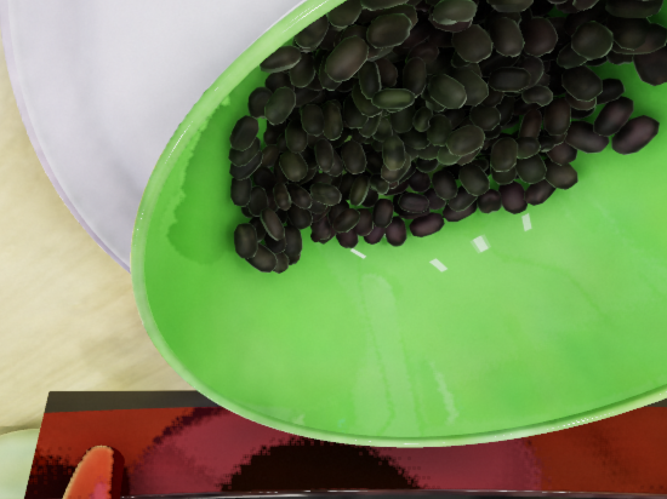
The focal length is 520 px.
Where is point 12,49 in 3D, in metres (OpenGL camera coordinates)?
(-0.083, 0.053, -0.116)

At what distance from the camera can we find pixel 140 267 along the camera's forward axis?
0.106 m

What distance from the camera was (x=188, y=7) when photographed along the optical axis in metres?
0.138

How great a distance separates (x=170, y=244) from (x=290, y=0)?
0.248 feet

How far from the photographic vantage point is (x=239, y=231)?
152 millimetres

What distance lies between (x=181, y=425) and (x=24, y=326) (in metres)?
0.096

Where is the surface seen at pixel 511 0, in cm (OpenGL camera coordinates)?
(3.4, 5.4, -12.6)

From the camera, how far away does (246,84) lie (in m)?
0.126

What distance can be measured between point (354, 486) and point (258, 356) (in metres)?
0.076

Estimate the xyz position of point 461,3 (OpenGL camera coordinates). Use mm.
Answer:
(23, 51, -118)

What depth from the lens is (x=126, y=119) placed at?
158 mm

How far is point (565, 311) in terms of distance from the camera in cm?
19.2

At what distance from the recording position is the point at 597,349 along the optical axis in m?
0.187

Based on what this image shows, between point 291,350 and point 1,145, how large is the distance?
0.409ft

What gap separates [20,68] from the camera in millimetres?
120

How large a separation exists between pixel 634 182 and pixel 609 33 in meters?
0.052

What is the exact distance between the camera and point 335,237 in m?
0.198
